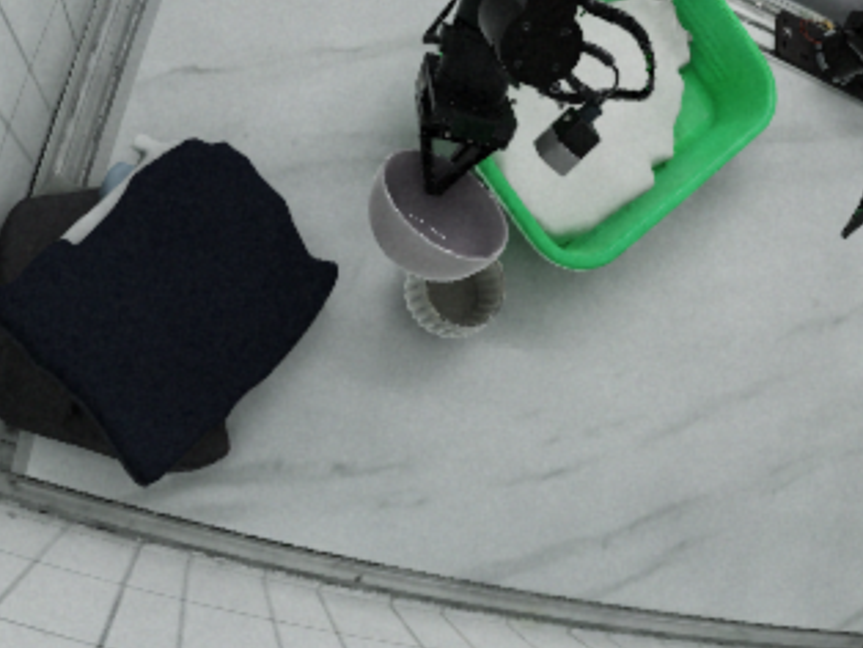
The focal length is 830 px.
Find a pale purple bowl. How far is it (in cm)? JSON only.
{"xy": [427, 248], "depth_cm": 59.0}
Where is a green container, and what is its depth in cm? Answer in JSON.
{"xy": [721, 83], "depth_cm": 87.4}
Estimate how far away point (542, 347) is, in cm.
85.6
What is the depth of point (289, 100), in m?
0.838
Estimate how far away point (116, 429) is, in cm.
70.6
